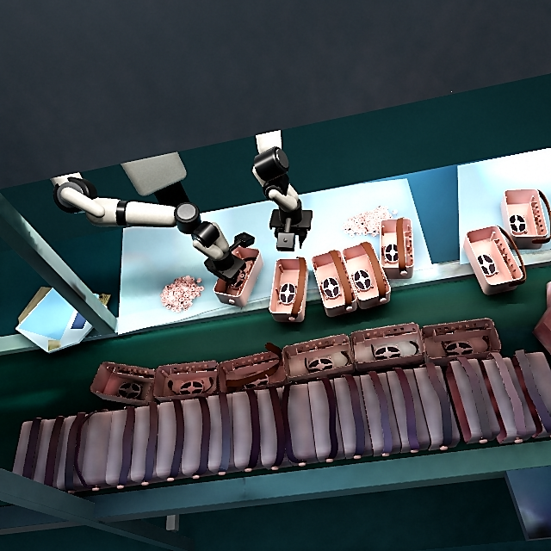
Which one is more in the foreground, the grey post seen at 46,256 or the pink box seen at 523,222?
grey post
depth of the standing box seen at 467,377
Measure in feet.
3
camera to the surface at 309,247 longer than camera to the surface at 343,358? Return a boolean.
true
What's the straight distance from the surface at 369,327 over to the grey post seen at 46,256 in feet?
3
